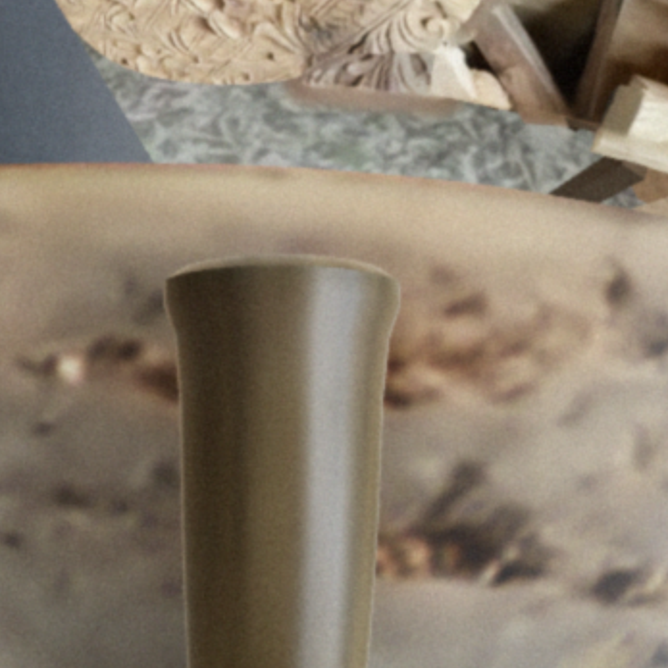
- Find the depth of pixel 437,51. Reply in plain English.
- In this image, the depth of pixel 437,51 is roughly 81 centimeters.
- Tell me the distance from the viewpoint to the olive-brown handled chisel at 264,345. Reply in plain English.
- From where the picture was taken, the olive-brown handled chisel at 264,345 is about 5 centimeters away.
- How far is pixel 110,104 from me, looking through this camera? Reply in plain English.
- Relative to the camera, pixel 110,104 sits at a depth of 46 centimeters.
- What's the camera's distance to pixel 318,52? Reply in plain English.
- From the lens, pixel 318,52 is about 84 centimeters away.
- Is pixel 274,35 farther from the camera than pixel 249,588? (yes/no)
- Yes.
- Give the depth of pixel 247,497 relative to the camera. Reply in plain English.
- The picture puts pixel 247,497 at a depth of 5 centimeters.
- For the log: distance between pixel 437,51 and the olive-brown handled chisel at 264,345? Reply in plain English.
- Taking depth into account, pixel 437,51 and the olive-brown handled chisel at 264,345 are 88 centimeters apart.
